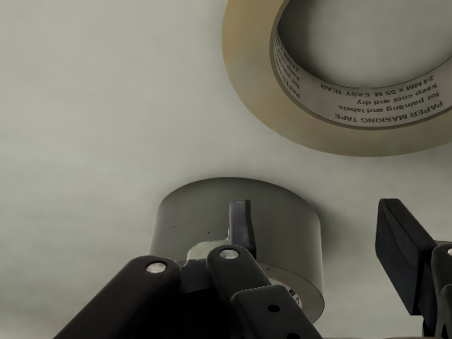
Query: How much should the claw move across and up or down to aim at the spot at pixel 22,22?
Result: Slide 115 millimetres left and 68 millimetres up.
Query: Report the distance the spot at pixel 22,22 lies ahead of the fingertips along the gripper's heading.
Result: That'd be 46 millimetres.
